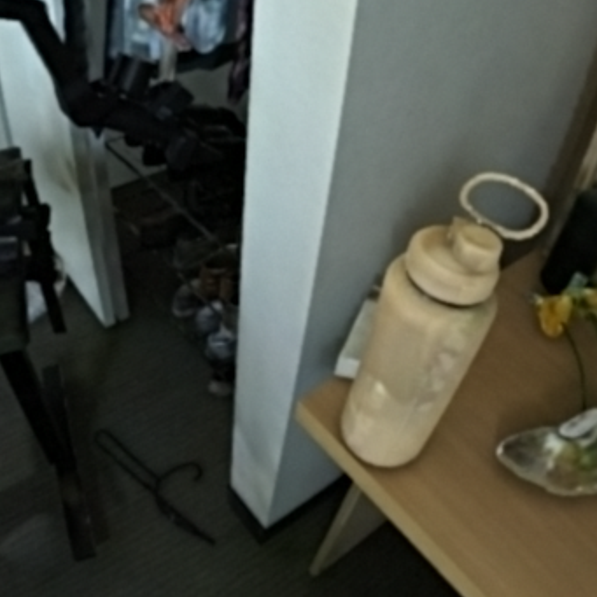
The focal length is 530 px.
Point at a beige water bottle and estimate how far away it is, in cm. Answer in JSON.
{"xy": [419, 365], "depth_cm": 38.2}
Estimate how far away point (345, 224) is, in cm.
54.9
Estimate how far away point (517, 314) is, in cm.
65.9
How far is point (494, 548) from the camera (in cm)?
44.5
